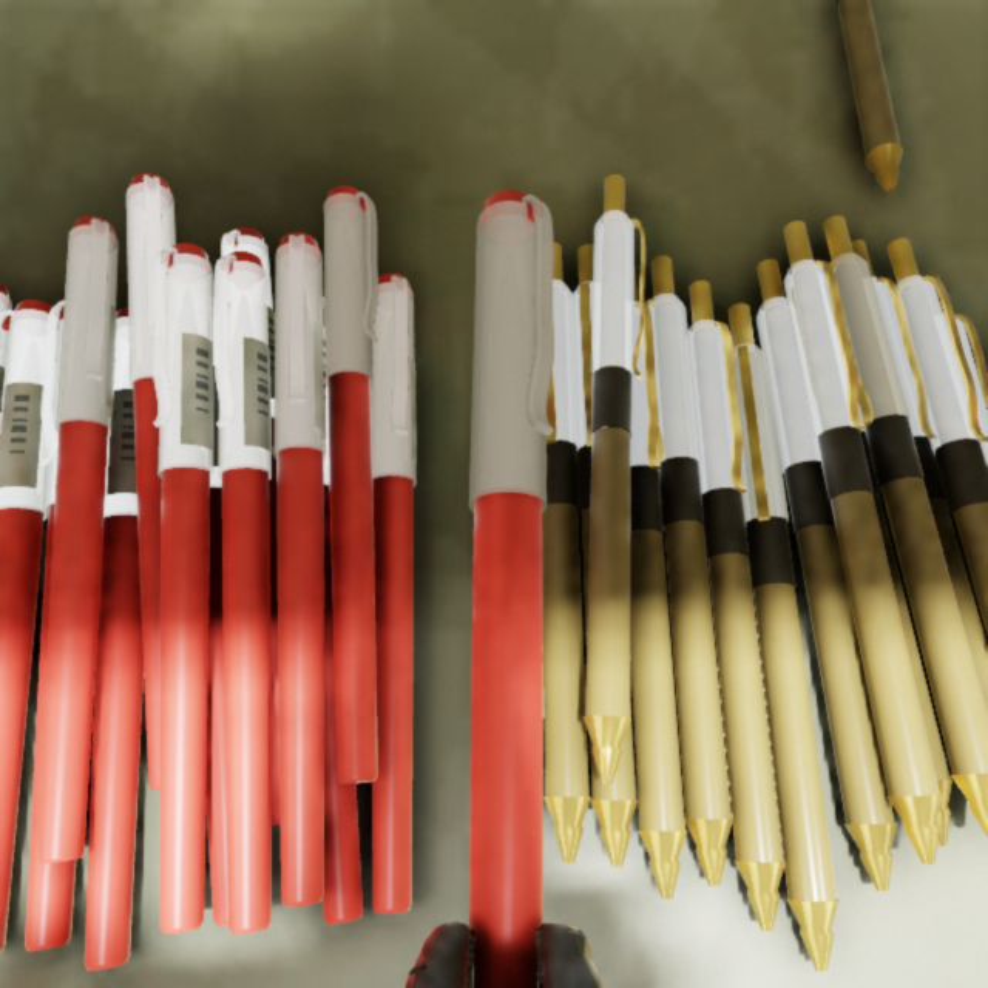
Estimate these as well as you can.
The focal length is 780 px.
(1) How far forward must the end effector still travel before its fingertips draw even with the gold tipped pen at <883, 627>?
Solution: Around 3 inches forward.
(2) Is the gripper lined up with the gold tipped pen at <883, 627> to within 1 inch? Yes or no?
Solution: No.
